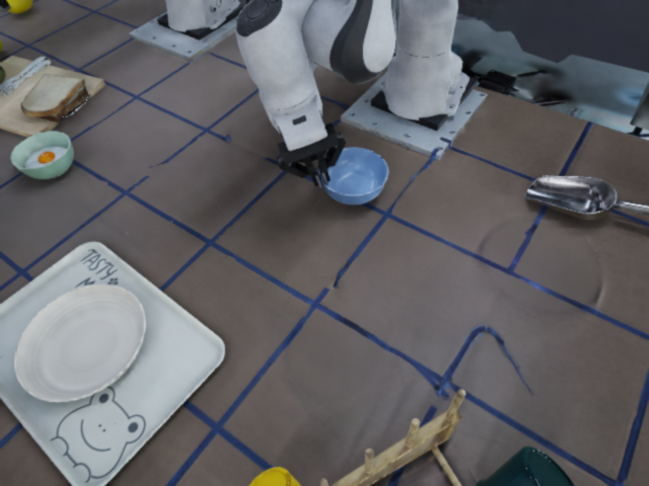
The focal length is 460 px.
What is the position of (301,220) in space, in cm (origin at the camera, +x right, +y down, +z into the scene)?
(-4.4, -4.4, 88.3)

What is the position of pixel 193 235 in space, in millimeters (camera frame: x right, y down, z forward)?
(-250, -14, 872)

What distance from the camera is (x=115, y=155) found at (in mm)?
1024

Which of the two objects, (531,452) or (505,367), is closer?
(531,452)

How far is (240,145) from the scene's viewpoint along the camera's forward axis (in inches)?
40.38

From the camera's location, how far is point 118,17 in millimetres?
1420

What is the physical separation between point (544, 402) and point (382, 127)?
0.635m

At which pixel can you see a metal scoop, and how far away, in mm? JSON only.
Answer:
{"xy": [571, 192], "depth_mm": 880}

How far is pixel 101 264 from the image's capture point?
83.4 cm

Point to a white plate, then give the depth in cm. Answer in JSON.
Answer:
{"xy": [70, 367], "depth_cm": 71.1}

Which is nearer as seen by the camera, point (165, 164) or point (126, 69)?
point (165, 164)

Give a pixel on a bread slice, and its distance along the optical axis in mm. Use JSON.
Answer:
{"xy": [50, 88], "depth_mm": 1113}

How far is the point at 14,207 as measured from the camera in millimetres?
939

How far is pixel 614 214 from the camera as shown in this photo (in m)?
0.858

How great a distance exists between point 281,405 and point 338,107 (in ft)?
2.329

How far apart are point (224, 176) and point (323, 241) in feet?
0.908

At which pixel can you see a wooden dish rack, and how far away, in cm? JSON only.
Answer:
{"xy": [411, 448], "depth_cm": 55.0}

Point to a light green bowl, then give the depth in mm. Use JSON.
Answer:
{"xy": [38, 142], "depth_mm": 998}

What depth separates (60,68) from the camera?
1.222 meters

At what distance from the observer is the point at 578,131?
3.295 feet

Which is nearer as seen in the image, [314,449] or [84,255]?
[314,449]

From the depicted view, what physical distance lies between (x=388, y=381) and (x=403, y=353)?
1.96 inches
